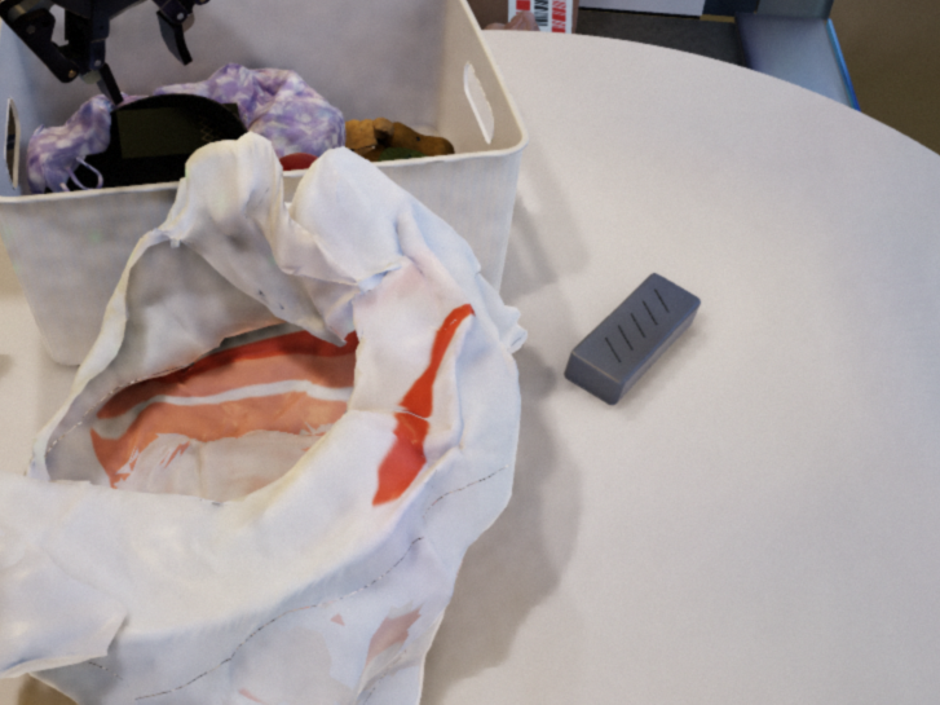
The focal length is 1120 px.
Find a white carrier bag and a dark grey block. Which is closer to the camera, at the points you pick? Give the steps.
White carrier bag: at (325, 338), depth ≈ 74.4 cm
Dark grey block: at (613, 371), depth ≈ 84.9 cm
Compare the depths: 74.4 < 84.9
Answer: white carrier bag
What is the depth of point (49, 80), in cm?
98.2
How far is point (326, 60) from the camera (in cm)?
103.6
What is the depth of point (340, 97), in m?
1.065
